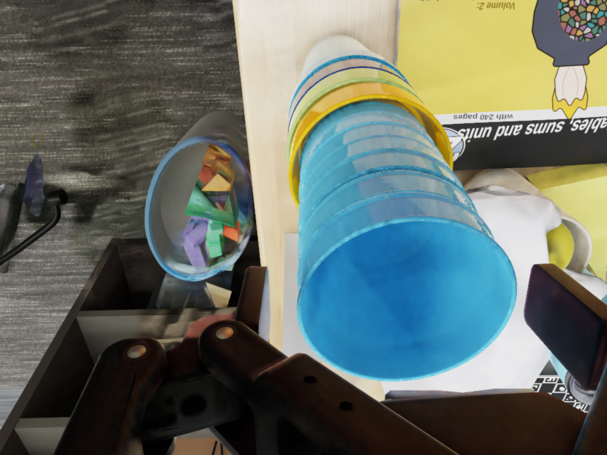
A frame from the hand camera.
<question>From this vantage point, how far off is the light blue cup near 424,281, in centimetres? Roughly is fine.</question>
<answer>21</answer>
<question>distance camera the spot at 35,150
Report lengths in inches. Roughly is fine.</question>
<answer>62</answer>
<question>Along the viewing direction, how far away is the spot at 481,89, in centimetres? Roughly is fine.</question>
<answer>45</answer>
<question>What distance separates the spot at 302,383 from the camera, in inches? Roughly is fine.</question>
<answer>3</answer>
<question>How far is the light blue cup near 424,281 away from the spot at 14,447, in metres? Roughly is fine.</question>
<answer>1.26</answer>
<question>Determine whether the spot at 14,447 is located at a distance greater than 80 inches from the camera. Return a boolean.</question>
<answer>False</answer>
